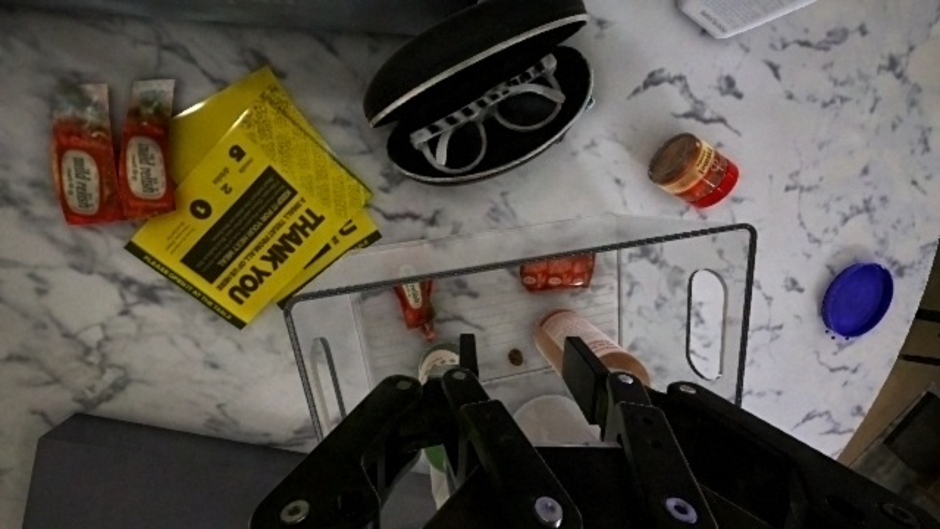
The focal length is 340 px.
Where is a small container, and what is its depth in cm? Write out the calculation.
Pixel: (682, 175)
Endpoints: (659, 148), (715, 188)
Span in the image = sqrt((715 - 659)**2 + (188 - 148)**2) = 69 px
True span ~ 5.6 cm
Distance from the camera = focal length * true span / span in the image = 340 * 5.6 / 69 = 27.6 cm
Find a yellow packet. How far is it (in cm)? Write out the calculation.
Pixel: (185, 138)
Endpoints: (167, 157), (278, 83)
Span in the image = sqrt((278 - 167)**2 + (157 - 83)**2) = 133 px
True span ~ 9.4 cm
Distance from the camera = focal length * true span / span in the image = 340 * 9.4 / 133 = 24.0 cm
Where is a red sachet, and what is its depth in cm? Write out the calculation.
Pixel: (156, 199)
Endpoints: (146, 80), (147, 218)
Span in the image = sqrt((147 - 146)**2 + (218 - 80)**2) = 138 px
True span ~ 9.2 cm
Distance from the camera = focal length * true span / span in the image = 340 * 9.2 / 138 = 22.7 cm
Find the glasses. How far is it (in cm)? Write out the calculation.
Pixel: (456, 137)
Endpoints: (427, 159), (558, 84)
Span in the image = sqrt((558 - 427)**2 + (159 - 84)**2) = 151 px
True span ~ 11.5 cm
Distance from the camera = focal length * true span / span in the image = 340 * 11.5 / 151 = 25.9 cm
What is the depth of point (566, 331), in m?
0.27
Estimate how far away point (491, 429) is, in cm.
8.4
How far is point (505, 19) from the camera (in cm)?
18.3
